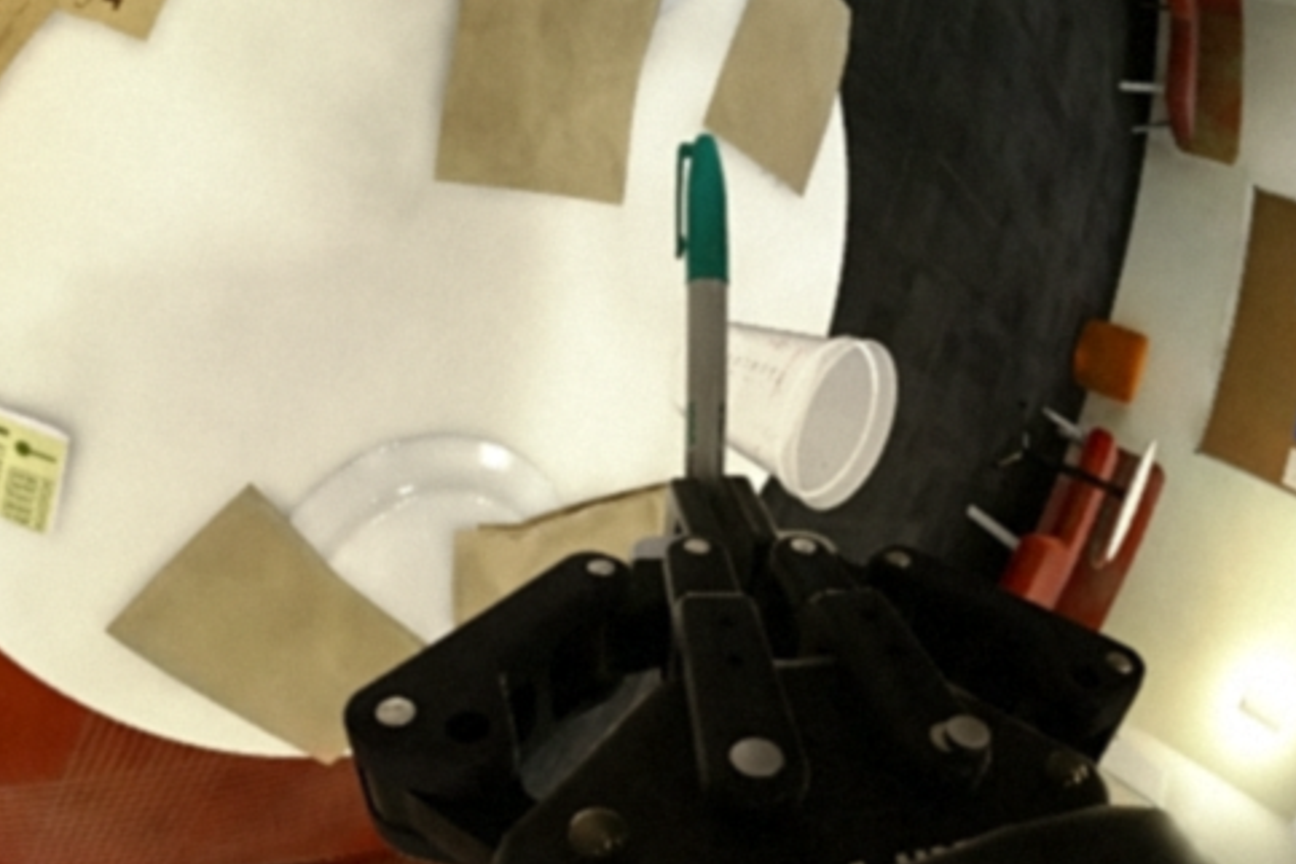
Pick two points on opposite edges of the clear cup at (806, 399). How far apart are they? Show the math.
Real size ≈ 8.5 cm
Edge pixels: (795, 496), (814, 335)
Size in pixels = √((814 - 795)² + (496 - 335)²) = 162 px
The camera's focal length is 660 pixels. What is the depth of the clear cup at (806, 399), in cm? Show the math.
Distance from the camera = focal length × real size / size in pixels = 660 × 8.5 / 162 = 34.6 cm
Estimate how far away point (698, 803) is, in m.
0.068
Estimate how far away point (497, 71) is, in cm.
26.4
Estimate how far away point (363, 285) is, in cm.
27.3
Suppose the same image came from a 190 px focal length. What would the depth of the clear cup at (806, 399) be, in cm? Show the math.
Distance from the camera = focal length × real size / size in pixels = 190 × 8.5 / 162 = 10.0 cm
